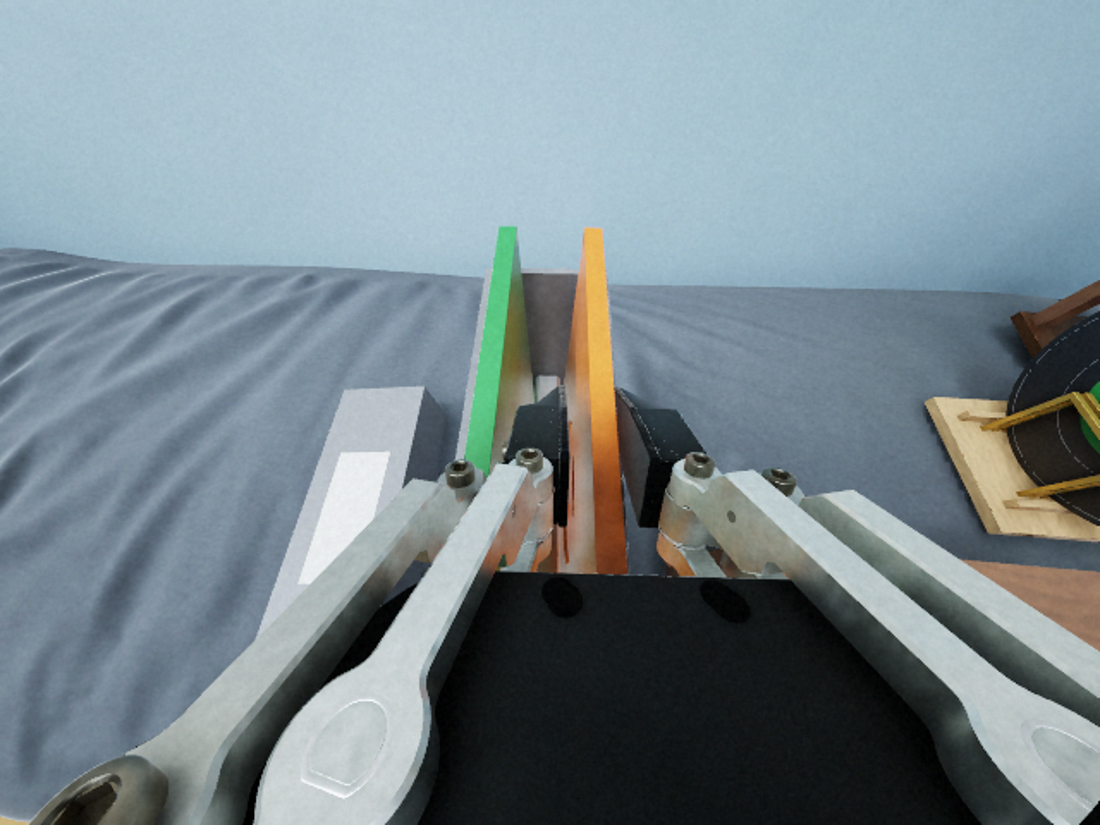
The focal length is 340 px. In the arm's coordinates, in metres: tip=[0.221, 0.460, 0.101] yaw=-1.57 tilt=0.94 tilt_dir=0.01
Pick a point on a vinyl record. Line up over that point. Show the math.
Vinyl record: pixel (1056, 452)
Where the gripper would land: (584, 403)
Error right in the picture ≈ 0.387 m
Error up in the picture ≈ 0.035 m (measured in the arm's xy plane; from this camera angle, the point appears below the landing spot)
Picture right, in the arm's axes = (cos(yaw), sin(yaw)) = (cos(-1.57), sin(-1.57)) = (0.001, -1.000)
Picture up, in the arm's axes = (-sin(yaw), cos(yaw)) = (1.000, 0.001)
Move = error right × picture right + error up × picture up = 0.387 × (0.001, -1.000) + 0.035 × (1.000, 0.001) = (0.035, -0.387) m
New position = tip + move = (0.221, 0.460) + (0.035, -0.387) = (0.256, 0.073) m
Length of the move = √(0.035² + (-0.387)²) = 0.389 m
Lined up before the move (within 0.02 m)? 0.389 ≥ 0.02, so no
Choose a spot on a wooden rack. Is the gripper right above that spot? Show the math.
Wooden rack: pixel (1006, 480)
Where the gripper would land: (584, 403)
Error right in the picture ≈ 0.369 m
Error up in the picture ≈ 0.019 m (measured in the arm's xy plane; from this camera angle, the point appears below the landing spot)
Picture right, in the arm's axes = (cos(yaw), sin(yaw)) = (cos(-1.57), sin(-1.57)) = (0.001, -1.000)
Picture up, in the arm's axes = (-sin(yaw), cos(yaw)) = (1.000, 0.001)
Move = error right × picture right + error up × picture up = 0.369 × (0.001, -1.000) + 0.019 × (1.000, 0.001) = (0.019, -0.369) m
New position = tip + move = (0.221, 0.460) + (0.019, -0.369) = (0.240, 0.091) m
Length of the move = √(0.019² + (-0.369)²) = 0.369 m
Lined up (within 0.02 m)? 0.369 ≥ 0.02, so no
